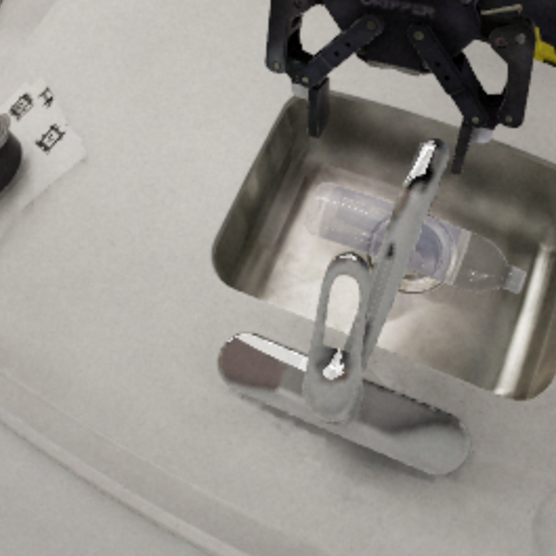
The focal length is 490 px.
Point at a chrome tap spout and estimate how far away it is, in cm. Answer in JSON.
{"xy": [416, 189], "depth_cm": 34.0}
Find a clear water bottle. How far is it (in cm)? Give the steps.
Position in the image: (471, 261)
Edge pixels: (453, 287), (474, 232)
Size in pixels = √((474 - 453)² + (287 - 232)²) = 59 px
Real size ≈ 7.1 cm
Depth = focal length · real size / size in pixels = 490 · 7.1 / 59 = 59.0 cm
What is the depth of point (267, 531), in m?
0.424
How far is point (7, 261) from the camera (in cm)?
56.4
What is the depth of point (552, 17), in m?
0.672
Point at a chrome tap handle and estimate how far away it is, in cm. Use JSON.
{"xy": [334, 391], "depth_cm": 35.4}
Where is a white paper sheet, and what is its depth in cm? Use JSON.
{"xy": [45, 131], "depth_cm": 60.3}
